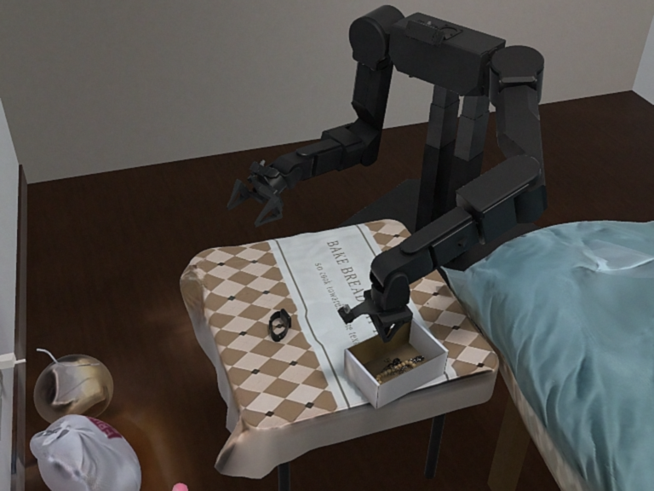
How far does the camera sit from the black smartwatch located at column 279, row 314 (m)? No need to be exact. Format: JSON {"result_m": 1.7}
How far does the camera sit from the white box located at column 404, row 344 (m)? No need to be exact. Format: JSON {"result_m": 1.7}
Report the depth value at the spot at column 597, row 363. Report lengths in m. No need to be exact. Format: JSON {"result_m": 1.5}
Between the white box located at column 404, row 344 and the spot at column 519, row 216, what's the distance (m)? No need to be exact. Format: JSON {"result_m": 0.4}
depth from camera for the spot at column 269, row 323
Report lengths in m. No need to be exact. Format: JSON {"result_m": 1.7}
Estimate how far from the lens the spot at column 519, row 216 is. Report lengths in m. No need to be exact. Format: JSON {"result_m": 1.5}
